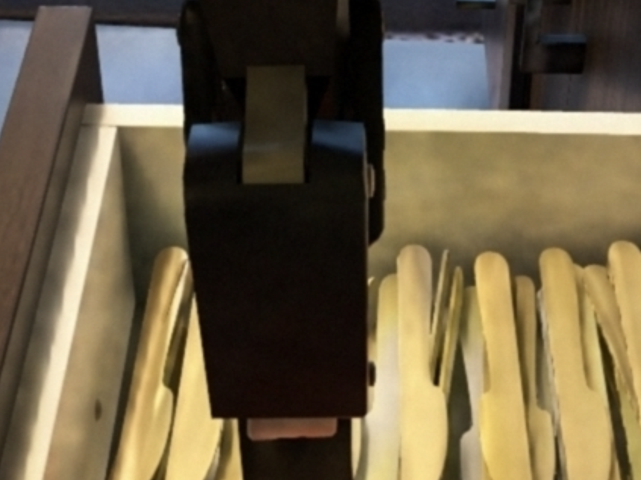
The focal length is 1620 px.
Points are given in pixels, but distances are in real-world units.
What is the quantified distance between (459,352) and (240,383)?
12.41 inches

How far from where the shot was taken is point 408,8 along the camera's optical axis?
2.156 m

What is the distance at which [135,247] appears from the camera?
585 mm

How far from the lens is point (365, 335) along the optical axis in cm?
25.9

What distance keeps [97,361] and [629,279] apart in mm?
180

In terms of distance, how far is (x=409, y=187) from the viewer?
0.564 meters

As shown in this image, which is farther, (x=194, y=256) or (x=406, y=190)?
(x=406, y=190)

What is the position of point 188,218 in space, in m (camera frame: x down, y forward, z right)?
(-0.003, 0.239, -0.019)

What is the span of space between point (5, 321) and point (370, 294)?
15.7 cm

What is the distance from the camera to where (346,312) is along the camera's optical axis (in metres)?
0.255

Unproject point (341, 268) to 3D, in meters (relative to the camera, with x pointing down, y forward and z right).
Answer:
(0.004, 0.247, 0.003)

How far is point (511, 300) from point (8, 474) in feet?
0.632

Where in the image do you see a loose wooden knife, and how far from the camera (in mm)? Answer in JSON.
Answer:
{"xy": [426, 433], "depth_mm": 486}

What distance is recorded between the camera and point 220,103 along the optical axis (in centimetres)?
32.4

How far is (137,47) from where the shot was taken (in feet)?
6.818

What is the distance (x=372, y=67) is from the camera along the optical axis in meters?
0.280
